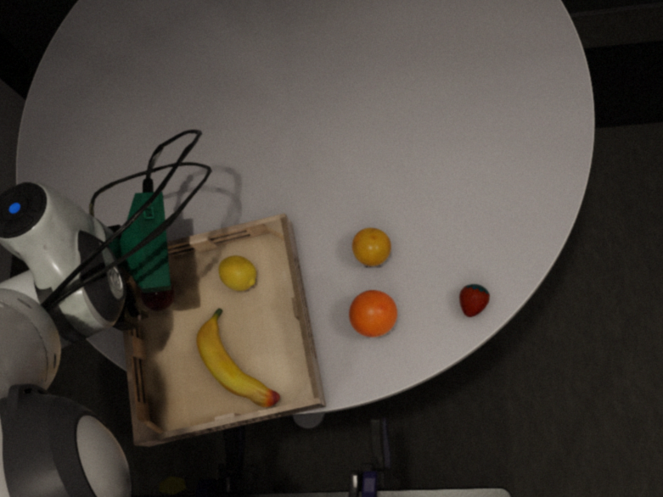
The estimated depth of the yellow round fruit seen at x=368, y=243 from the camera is 114.0 centimetres.
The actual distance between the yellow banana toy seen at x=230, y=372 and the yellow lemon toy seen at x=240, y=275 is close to 14.8 centimetres.
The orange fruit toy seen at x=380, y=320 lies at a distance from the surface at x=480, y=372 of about 81.8 centimetres.
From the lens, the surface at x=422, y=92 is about 126.1 centimetres away.
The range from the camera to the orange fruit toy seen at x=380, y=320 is 109.9 centimetres.
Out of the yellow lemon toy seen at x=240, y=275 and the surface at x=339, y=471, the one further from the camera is the surface at x=339, y=471.
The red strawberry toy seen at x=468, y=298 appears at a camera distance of 110.6 centimetres.
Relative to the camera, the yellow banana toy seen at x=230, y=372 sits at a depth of 113.9 centimetres.
